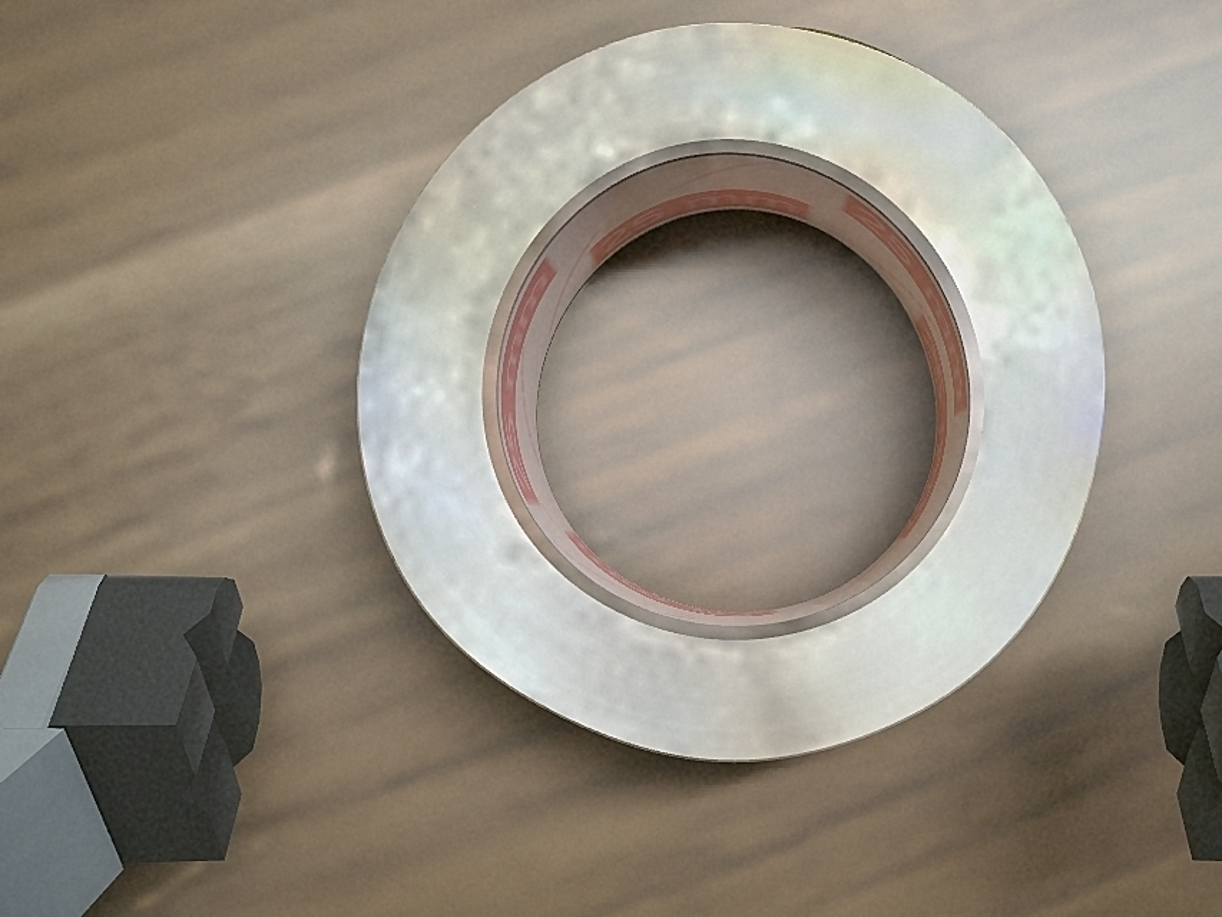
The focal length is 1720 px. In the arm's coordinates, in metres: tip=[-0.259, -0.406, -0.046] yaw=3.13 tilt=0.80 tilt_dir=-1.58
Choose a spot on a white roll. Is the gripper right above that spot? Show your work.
White roll: at (655, 103)
Spot straight below the gripper: (715, 598)
Gap right in the image ≈ -0.006 m
Gap up in the image ≈ 0.045 m
Image right, in the arm's axes = (cos(yaw), sin(yaw)) = (cos(3.13), sin(3.13)) = (-1.000, 0.012)
Image up, in the arm's axes = (-sin(yaw), cos(yaw)) = (-0.012, -1.000)
Move = gap right × image right + gap up × image up = -0.006 × (-1.000, 0.012) + 0.045 × (-0.012, -1.000) = (0.005, -0.045) m
Goal = tip + move = (-0.259, -0.406) + (0.005, -0.045) = (-0.254, -0.451) m
Distance to move = √(0.005² + (-0.045)²) = 0.045 m
Lined up (within 0.02 m)? 0.045 ≥ 0.02, so no
